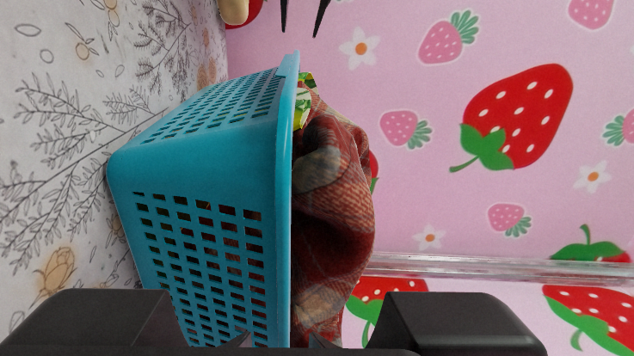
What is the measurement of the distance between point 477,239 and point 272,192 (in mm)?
611

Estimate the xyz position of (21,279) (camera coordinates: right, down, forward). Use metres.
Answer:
(-0.120, 0.041, 0.105)

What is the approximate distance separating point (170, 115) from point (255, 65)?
0.982 feet

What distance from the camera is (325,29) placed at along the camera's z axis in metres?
0.45

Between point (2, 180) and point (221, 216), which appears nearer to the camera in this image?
point (2, 180)

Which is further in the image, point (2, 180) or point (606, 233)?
point (606, 233)

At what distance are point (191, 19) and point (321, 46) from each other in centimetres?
24.3

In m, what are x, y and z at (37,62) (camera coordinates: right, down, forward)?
(-0.118, -0.049, 0.106)

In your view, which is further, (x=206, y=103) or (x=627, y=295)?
(x=627, y=295)

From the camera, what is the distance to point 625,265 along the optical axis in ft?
2.16

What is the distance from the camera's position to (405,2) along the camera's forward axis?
44.6 centimetres

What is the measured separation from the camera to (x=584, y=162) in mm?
571

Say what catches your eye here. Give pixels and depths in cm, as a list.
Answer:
- blue basket (263, 149): 12.6 cm

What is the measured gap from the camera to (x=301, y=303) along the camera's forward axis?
0.20 meters

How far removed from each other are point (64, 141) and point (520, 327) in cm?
17.1

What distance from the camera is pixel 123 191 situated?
15.0 centimetres

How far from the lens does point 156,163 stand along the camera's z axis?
14.0 cm

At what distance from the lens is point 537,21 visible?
47.1 centimetres
